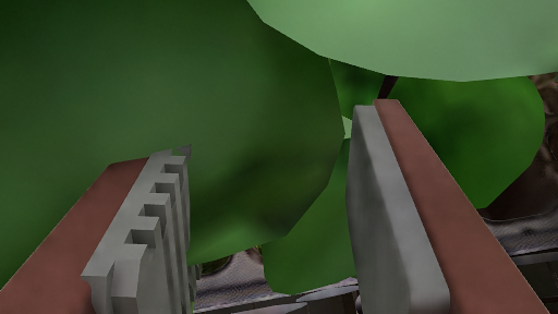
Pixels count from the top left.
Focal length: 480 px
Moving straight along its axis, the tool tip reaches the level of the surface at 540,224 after 3.2 in.
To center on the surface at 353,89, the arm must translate right.
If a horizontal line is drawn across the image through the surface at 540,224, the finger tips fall above it.
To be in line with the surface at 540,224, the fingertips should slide 3.7 in right.
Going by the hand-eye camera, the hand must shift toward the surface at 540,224 down.
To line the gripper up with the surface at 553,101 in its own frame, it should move 4.6 in right and 1.6 in down.
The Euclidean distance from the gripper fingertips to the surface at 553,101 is 7.1 in.
